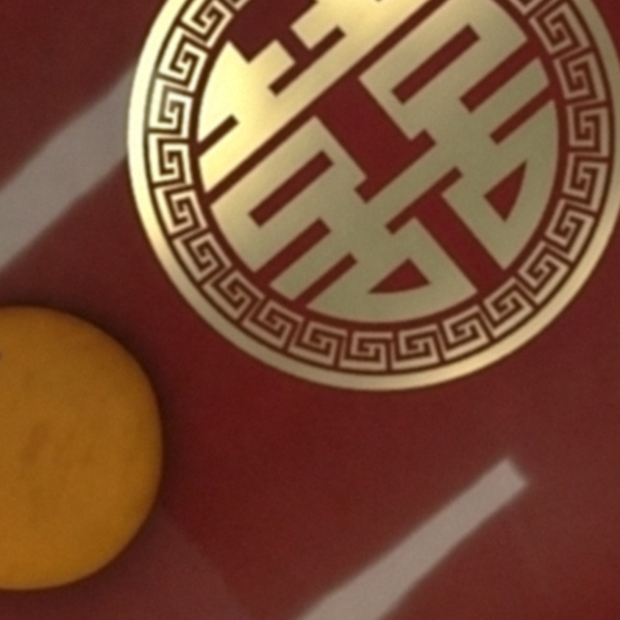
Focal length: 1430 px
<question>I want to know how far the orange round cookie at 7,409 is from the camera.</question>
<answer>~8.0 in</answer>
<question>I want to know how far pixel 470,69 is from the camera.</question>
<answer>~7.9 in</answer>
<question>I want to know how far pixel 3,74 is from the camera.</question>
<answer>~8.1 in</answer>
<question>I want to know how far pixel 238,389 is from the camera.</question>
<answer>~8.3 in</answer>
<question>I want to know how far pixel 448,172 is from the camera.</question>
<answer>~8.0 in</answer>
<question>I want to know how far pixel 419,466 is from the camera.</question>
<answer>~8.3 in</answer>
